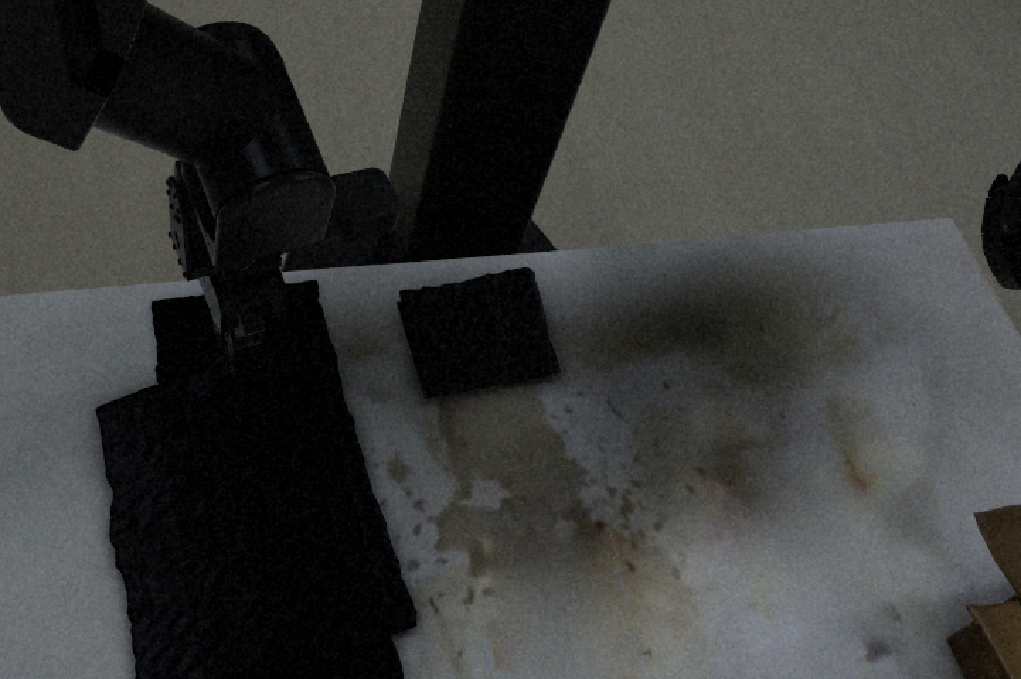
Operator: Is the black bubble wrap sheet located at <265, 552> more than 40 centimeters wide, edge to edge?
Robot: no
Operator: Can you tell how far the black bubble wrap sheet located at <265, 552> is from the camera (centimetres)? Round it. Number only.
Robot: 91
